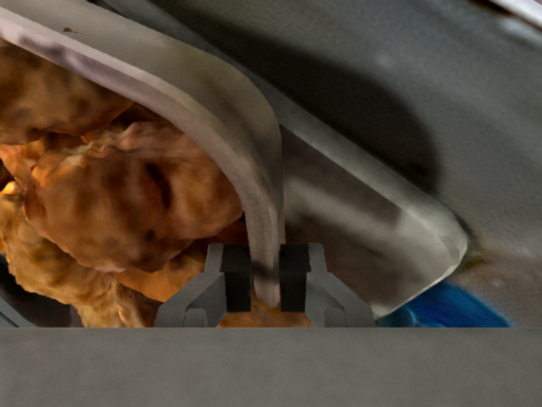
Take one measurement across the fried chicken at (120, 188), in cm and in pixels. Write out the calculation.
Physical span: about 4.8 cm
Edges: (90, 141), (167, 261)
Span in the image = sqrt((167 - 90)^2 + (261 - 141)^2) = 143 px
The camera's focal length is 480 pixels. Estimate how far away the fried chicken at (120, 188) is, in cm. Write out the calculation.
Distance = focal length * physical span / span in the image = 480 * 4.8 / 143 = 16.1 cm
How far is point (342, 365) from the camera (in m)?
0.11
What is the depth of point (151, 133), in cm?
15.8
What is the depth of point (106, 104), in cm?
15.5
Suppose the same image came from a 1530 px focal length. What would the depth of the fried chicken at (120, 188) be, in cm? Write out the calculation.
Distance = focal length * physical span / span in the image = 1530 * 4.8 / 143 = 51.4 cm
